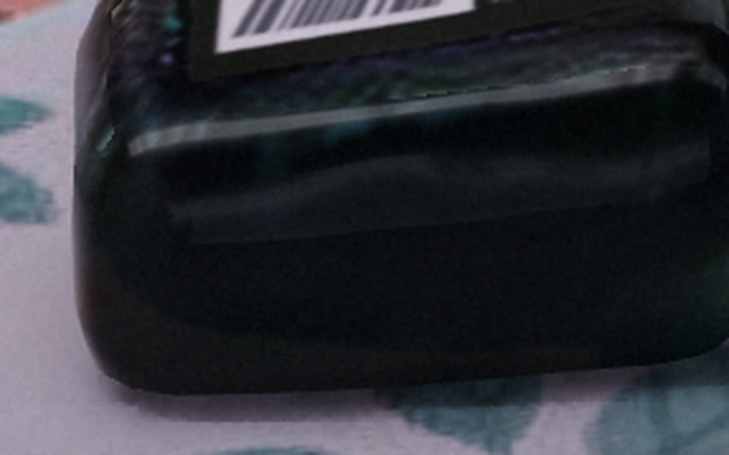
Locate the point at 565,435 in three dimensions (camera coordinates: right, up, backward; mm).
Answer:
(22, -23, -721)

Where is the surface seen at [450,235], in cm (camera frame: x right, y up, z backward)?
(1.0, -0.1, -71.6)

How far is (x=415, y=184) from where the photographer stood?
0.715 metres

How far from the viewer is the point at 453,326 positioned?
2.367 feet

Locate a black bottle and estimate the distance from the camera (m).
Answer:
(321,219), 0.715 m

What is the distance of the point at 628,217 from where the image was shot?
0.717m

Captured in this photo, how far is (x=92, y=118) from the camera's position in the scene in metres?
0.724

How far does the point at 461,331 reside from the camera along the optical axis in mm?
722

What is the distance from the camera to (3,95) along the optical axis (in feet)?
2.590

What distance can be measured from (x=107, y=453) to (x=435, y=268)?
0.042 m

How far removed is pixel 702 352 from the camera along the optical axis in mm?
728

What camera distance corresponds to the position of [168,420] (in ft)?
2.386
